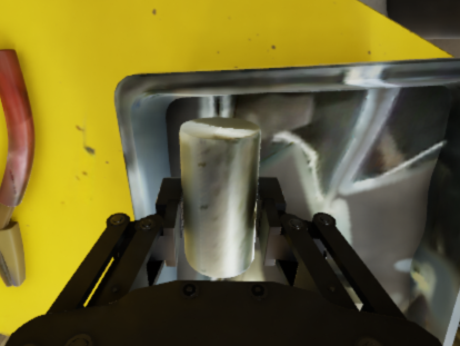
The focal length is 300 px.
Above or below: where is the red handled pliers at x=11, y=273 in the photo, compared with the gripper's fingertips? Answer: Below.
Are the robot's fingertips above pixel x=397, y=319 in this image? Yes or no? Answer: Yes.
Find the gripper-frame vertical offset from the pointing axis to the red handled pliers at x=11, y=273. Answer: Down 13.0 centimetres.
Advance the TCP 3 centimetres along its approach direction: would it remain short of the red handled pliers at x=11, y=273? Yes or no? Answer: Yes.
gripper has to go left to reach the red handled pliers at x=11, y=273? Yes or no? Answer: Yes.
